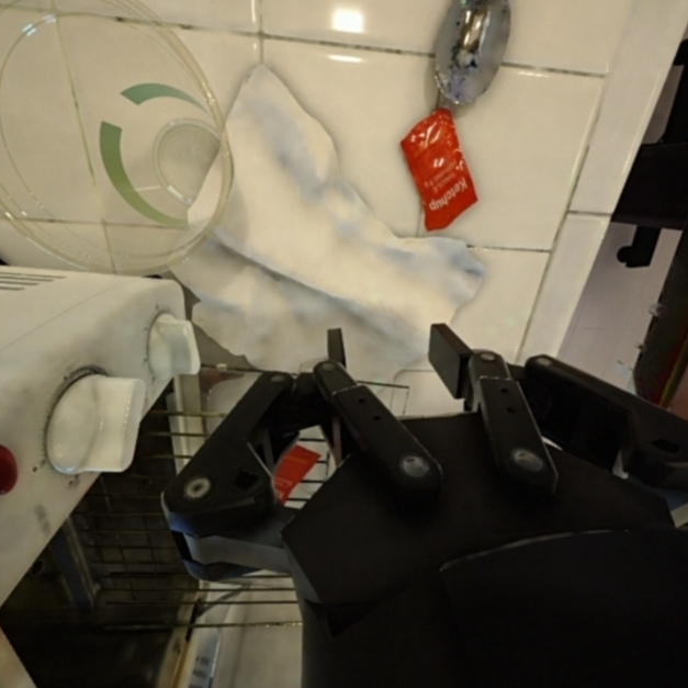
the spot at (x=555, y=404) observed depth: 12.7cm
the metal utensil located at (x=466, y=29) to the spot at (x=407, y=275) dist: 15.0cm
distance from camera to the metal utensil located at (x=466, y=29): 19.6cm
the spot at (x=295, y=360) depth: 27.0cm
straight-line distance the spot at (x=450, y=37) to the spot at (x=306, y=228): 13.8cm
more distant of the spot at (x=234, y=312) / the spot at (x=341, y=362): The spot at (x=234, y=312)
